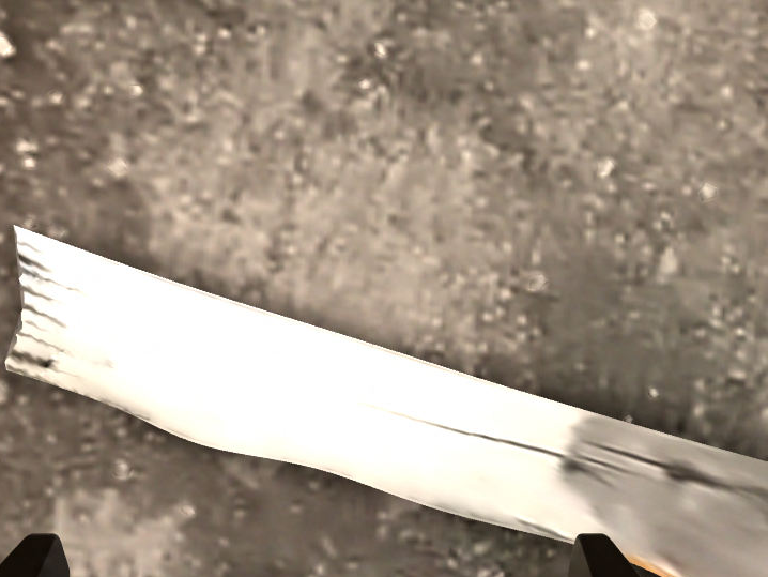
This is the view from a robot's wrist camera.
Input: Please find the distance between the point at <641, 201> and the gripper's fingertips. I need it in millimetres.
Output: Approx. 300 millimetres
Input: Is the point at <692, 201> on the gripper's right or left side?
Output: Right
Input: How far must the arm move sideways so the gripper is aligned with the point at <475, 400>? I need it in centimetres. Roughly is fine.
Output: Right by 5 centimetres
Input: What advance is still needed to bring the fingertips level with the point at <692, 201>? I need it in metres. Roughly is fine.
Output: Approx. 0.26 metres
